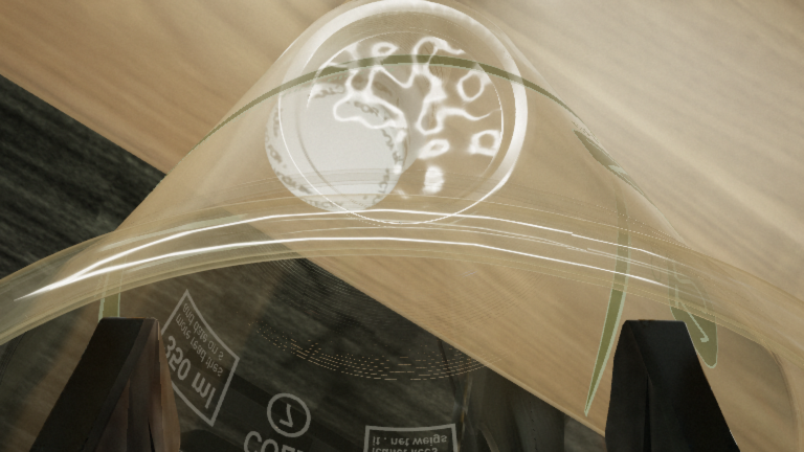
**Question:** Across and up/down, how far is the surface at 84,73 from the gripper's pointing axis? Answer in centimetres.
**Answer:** You'd move 12.3 cm left and 4.7 cm down.

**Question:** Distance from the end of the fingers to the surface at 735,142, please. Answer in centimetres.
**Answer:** I estimate 22.4 cm.

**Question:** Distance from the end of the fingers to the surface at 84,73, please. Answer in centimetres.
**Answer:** I estimate 26.1 cm.

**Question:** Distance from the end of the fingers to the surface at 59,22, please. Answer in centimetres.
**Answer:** I estimate 26.2 cm.

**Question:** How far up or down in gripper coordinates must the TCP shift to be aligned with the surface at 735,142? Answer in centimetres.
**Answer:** The gripper should go 5.6 cm down.

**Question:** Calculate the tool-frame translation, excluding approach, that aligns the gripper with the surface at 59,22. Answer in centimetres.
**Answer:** It's 12.9 cm left and 2.7 cm down in the gripper's frame.

